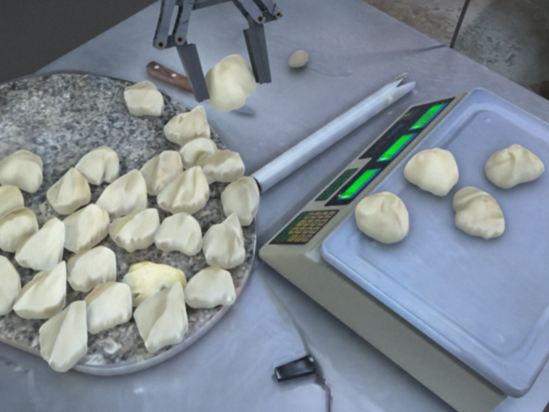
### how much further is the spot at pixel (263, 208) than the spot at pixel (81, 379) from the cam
141 mm

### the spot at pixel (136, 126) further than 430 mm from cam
yes

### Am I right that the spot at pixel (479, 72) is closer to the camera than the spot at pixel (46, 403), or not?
no

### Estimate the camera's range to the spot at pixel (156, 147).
802 mm

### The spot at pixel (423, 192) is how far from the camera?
662 mm

